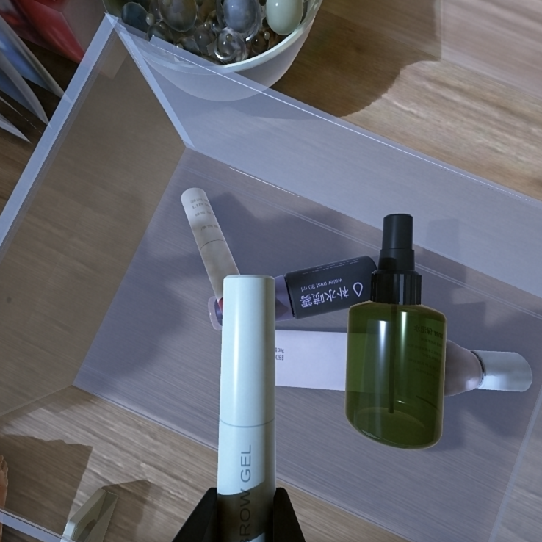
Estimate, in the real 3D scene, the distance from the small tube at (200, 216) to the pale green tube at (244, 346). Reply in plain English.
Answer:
It's about 10.0 cm.
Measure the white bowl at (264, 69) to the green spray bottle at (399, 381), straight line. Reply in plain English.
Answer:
Around 15.4 cm.
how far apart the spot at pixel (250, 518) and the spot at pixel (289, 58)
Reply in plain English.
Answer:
My estimate is 18.2 cm.
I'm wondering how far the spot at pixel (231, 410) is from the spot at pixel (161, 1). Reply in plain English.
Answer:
Approximately 16.6 cm.
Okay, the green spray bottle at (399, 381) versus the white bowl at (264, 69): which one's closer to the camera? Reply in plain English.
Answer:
Pretty sure it's the green spray bottle.
